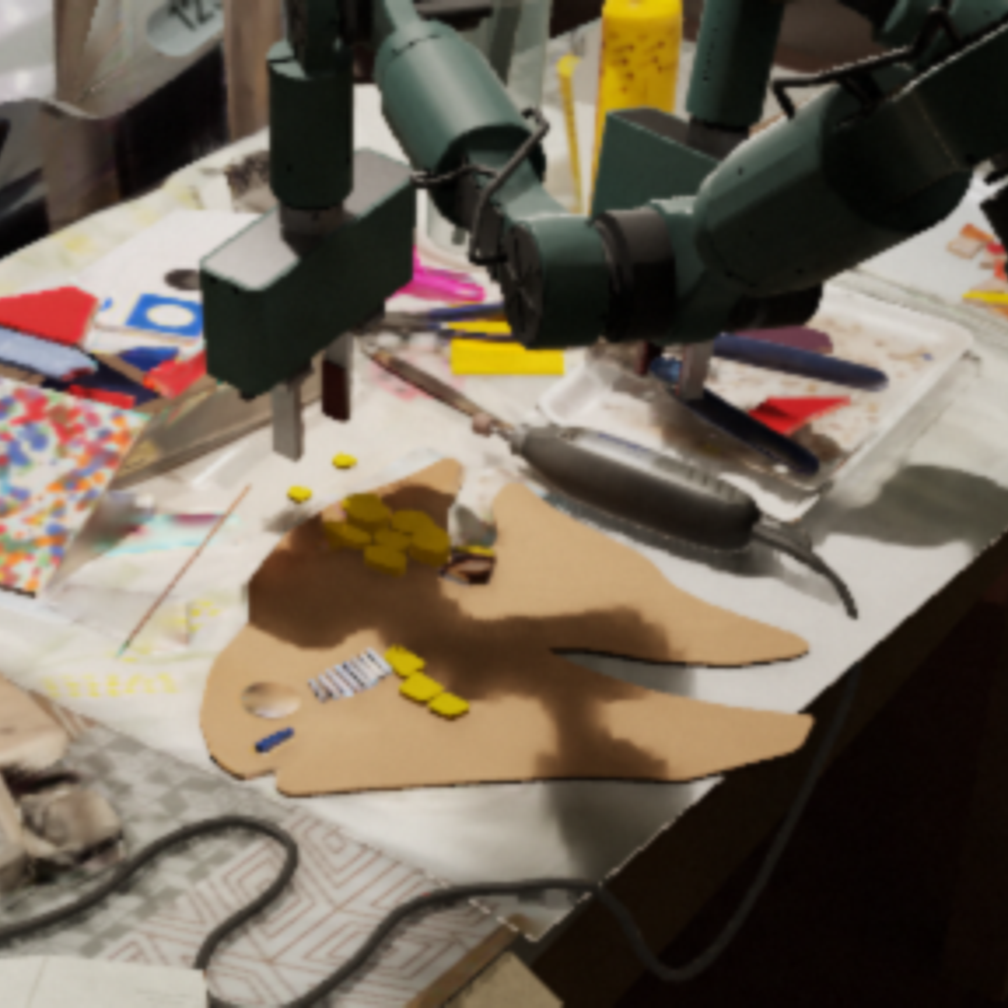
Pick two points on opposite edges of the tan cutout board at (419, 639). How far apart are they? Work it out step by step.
Real span: about 31.3 cm
Endpoints: (224, 647), (779, 626)
Apparent span = sqrt((779 - 224)^2 + (647 - 626)^2) = 555 px
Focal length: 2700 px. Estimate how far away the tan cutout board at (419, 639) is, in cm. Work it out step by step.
Depth = focal length * real span / apparent span = 2700 * 31.3 / 555 = 152.3 cm
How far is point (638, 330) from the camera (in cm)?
120.6
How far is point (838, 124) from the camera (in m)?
1.00
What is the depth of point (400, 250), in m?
1.56
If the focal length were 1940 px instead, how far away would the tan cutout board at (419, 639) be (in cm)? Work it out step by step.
Depth = focal length * real span / apparent span = 1940 * 31.3 / 555 = 109.4 cm
